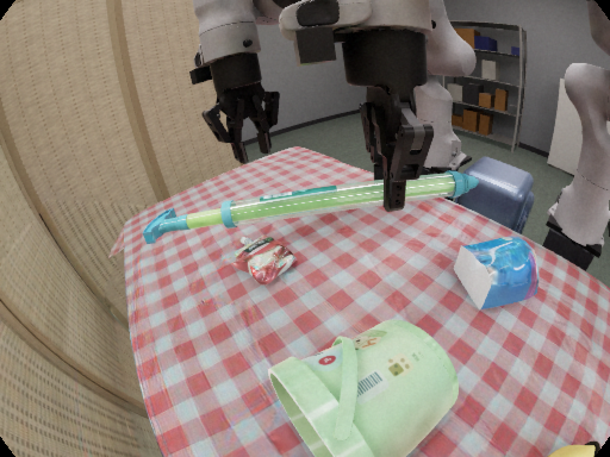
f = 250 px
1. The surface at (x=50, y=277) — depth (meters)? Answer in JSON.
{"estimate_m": 0.476}
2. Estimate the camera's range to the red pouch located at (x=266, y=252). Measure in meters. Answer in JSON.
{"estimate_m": 0.430}
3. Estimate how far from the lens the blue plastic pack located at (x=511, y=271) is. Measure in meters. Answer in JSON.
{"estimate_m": 0.284}
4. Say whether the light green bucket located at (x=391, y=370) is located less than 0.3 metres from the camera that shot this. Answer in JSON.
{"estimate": true}
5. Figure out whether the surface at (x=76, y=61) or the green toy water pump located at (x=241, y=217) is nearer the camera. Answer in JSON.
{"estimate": "green toy water pump located at (x=241, y=217)"}
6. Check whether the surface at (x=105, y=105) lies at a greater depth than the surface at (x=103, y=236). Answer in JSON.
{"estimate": false}
